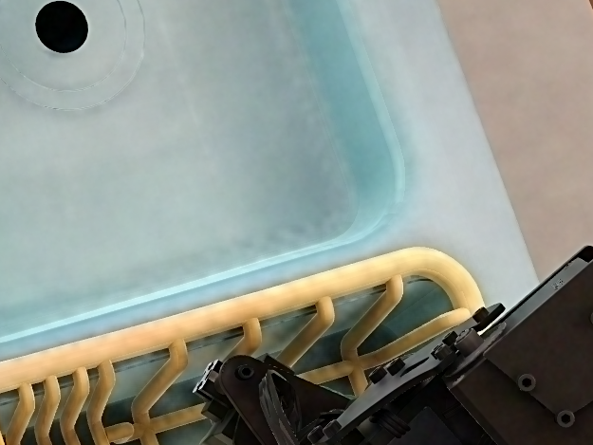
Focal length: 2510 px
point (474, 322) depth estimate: 63.2 centimetres
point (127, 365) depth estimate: 75.1 centimetres
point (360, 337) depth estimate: 81.2 centimetres
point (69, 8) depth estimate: 86.2 centimetres
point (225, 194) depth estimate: 83.4 centimetres
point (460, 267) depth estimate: 78.7 centimetres
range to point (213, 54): 84.7 centimetres
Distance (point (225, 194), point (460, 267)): 9.2 centimetres
